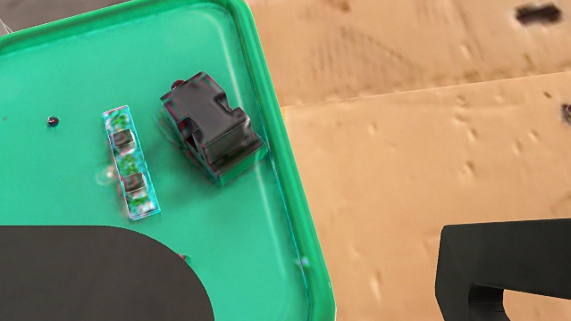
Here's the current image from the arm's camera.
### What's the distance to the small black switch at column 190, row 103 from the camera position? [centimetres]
about 22.4 centimetres

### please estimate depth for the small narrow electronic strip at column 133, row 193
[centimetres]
about 22.0 centimetres

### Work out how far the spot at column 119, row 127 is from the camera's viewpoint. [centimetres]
about 24.2 centimetres

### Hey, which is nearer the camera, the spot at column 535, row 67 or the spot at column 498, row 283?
the spot at column 498, row 283

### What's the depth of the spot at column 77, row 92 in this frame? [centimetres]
about 25.9 centimetres

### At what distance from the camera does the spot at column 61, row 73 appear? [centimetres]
about 26.6 centimetres

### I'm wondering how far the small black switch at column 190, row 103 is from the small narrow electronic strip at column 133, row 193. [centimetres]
about 4.1 centimetres

